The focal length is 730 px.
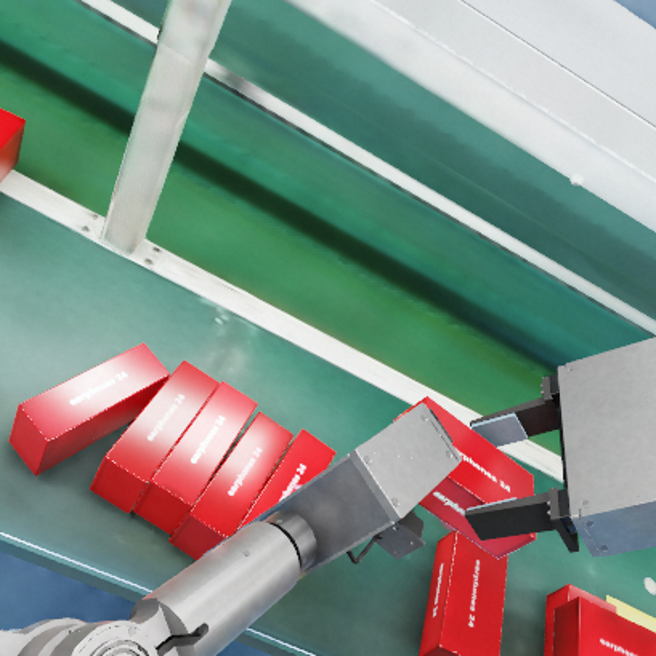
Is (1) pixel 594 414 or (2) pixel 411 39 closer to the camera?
(1) pixel 594 414

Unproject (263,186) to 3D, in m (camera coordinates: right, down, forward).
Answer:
(-0.086, -0.193, 0.993)

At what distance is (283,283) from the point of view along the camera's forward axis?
90.5cm

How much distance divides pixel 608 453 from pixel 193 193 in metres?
0.63

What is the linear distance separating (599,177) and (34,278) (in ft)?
1.86

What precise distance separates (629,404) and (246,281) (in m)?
0.50

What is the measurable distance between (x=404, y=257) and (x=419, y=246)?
0.142ft

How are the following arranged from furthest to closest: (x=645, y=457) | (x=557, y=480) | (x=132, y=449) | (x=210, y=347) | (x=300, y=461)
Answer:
(x=557, y=480) > (x=210, y=347) > (x=300, y=461) > (x=132, y=449) > (x=645, y=457)

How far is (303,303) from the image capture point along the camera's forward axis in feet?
2.95

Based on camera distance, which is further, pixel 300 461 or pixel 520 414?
pixel 300 461

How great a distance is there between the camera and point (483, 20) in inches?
24.06

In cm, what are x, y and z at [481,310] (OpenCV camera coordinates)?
(22.5, -2.6, 104.0)

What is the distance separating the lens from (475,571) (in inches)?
28.37

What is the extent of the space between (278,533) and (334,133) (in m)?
0.83

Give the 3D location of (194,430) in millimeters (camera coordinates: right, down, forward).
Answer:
(-116, 90, 656)

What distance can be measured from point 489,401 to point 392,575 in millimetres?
296

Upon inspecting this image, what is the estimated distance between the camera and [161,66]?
2.107 ft

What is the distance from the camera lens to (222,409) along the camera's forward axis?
2.229 ft

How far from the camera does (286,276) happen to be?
91.3 cm

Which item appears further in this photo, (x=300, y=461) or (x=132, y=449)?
(x=300, y=461)

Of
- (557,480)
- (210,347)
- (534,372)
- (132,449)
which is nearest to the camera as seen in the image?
(132,449)

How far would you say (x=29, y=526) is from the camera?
0.62 m

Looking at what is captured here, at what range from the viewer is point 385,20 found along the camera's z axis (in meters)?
0.63
